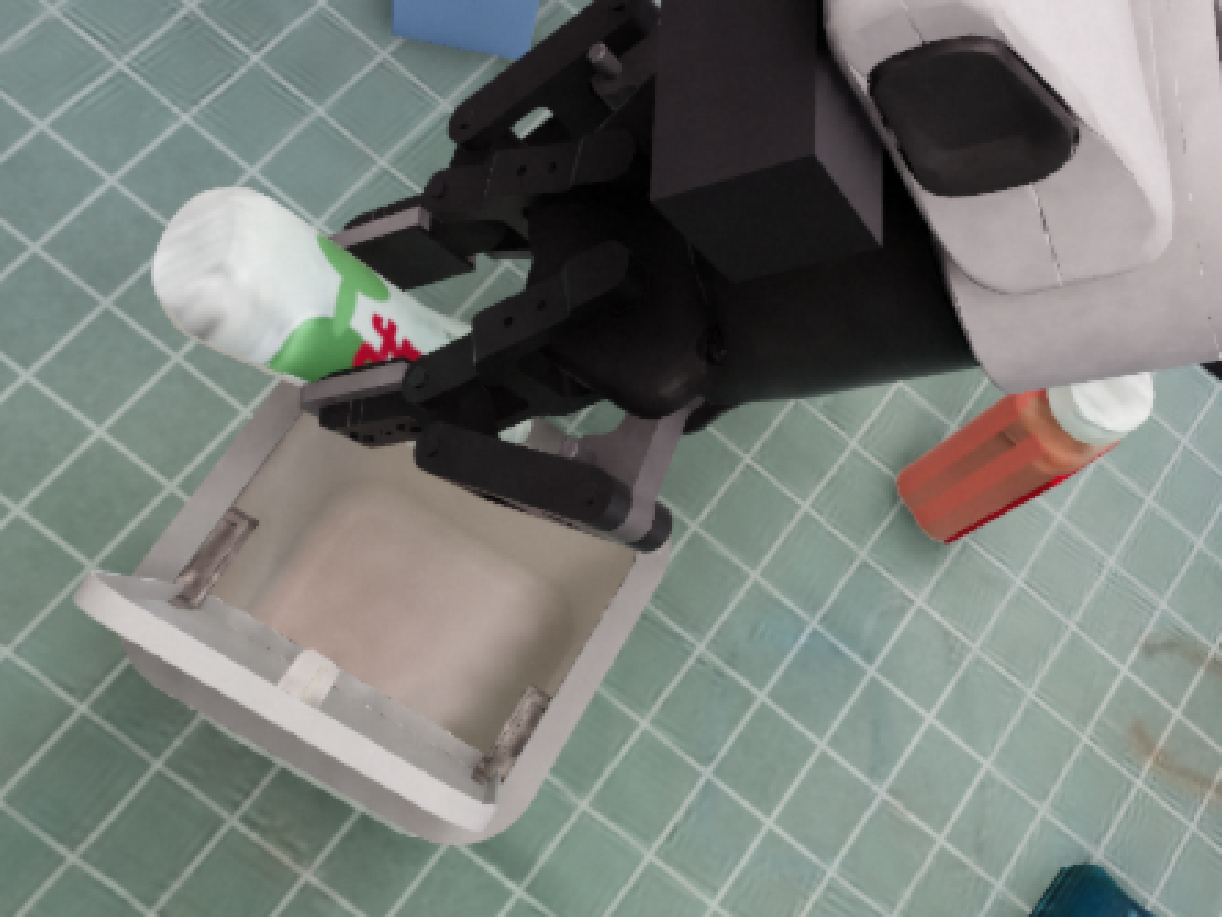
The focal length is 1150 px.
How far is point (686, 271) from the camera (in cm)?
24.0
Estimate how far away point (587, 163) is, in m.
0.249
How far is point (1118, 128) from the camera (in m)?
0.162
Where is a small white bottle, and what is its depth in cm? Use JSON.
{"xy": [243, 238], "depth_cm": 25.8}
